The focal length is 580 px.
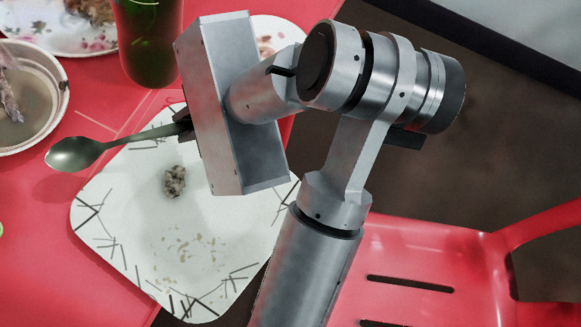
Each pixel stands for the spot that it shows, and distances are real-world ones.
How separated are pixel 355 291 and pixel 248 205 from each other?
0.38 metres

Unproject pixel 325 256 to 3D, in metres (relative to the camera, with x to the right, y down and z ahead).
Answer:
(0.022, 0.058, 0.361)

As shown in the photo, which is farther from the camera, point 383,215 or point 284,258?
point 383,215

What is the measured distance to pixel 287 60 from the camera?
36.1 cm

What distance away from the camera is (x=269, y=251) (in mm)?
638

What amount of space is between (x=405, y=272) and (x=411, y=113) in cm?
70.6

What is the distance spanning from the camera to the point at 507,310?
99.4 centimetres

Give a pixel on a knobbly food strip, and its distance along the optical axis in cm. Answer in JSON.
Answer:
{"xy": [10, 106], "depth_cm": 66.3}

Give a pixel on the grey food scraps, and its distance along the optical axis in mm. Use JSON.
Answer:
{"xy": [171, 175], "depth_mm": 670}

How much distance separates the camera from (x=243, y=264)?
25.08 inches

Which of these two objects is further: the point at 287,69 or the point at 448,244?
the point at 448,244

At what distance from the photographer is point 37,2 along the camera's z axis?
2.464 feet

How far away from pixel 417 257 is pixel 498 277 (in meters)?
0.15

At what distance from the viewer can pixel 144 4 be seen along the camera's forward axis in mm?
573

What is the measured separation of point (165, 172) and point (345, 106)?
1.230 feet

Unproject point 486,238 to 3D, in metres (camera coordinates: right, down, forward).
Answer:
(0.349, 0.132, 1.025)

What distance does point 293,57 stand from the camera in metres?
0.36

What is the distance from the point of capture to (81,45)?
2.411ft

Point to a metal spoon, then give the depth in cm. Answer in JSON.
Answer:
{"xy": [78, 153], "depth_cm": 58.8}

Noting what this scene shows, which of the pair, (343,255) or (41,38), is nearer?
(343,255)
